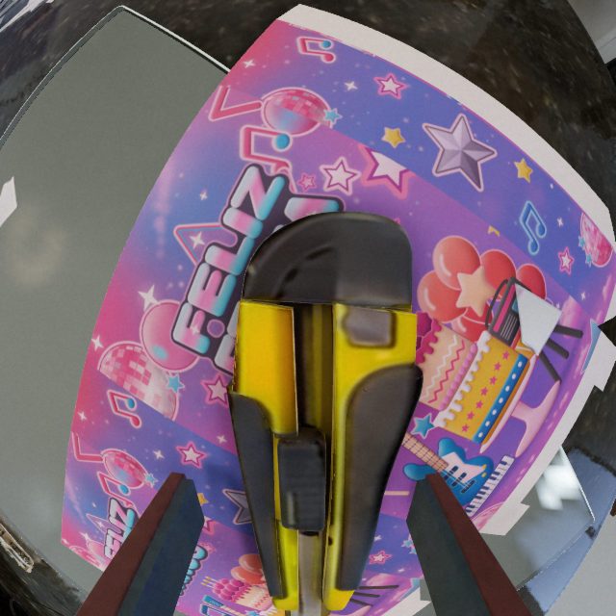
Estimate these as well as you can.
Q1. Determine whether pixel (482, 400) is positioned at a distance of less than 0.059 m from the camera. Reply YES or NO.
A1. NO

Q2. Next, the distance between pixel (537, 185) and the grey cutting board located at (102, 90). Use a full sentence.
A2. The distance of pixel (537, 185) from the grey cutting board located at (102, 90) is about 0.168 m.

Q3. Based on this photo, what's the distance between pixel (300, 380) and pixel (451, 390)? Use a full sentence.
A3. The distance separating pixel (300, 380) and pixel (451, 390) is roughly 0.051 m.

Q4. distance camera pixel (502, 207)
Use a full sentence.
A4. Pixel (502, 207) has a depth from the camera of 0.083 m.

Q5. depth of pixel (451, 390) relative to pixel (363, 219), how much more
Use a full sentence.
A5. Pixel (451, 390) sits deeper in the scene than pixel (363, 219), by 0.023 m.

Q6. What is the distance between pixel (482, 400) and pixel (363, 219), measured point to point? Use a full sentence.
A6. The segment joining pixel (482, 400) and pixel (363, 219) has a length of 0.073 m.

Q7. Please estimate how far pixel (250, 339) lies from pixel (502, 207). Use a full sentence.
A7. Measured in 3D, the distance from pixel (250, 339) to pixel (502, 207) is 0.089 m.

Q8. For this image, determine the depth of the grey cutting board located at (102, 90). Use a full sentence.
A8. As far as I can tell, the grey cutting board located at (102, 90) is 0.079 m from the camera.

